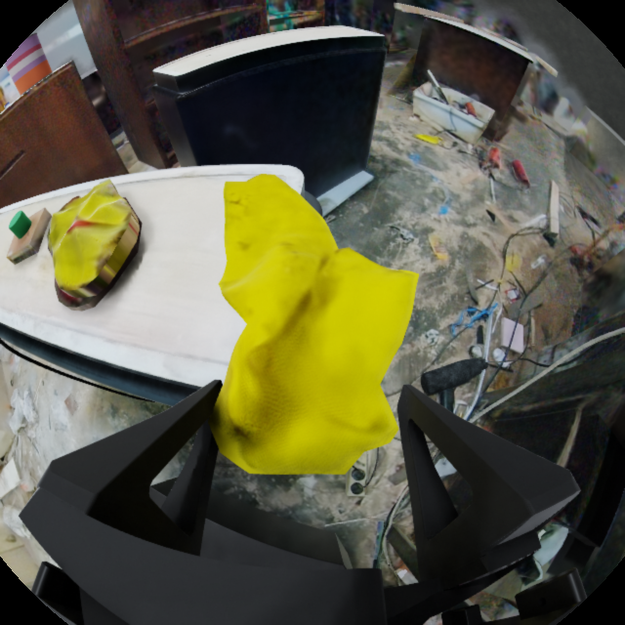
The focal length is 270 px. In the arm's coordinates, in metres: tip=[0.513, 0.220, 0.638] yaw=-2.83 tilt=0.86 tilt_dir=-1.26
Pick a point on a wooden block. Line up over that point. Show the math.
Wooden block: at (39, 222)
Spot straight below the gripper: (309, 417)
Error right in the picture ≈ -0.351 m
Error up in the picture ≈ 0.170 m
Picture right, in the arm's axes = (cos(yaw), sin(yaw)) = (cos(-2.83), sin(-2.83)) = (-0.952, -0.307)
Picture up, in the arm's axes = (-sin(yaw), cos(yaw)) = (0.307, -0.952)
Move = error right × picture right + error up × picture up = -0.351 × (-0.952, -0.307) + 0.170 × (0.307, -0.952) = (0.386, -0.054) m
Target = tip + move = (0.513, 0.220) + (0.386, -0.054) = (0.899, 0.166) m
Distance to move = √(0.386² + (-0.054)²) = 0.390 m
Lined up already (within 0.02 m)? 0.390 ≥ 0.02, so no
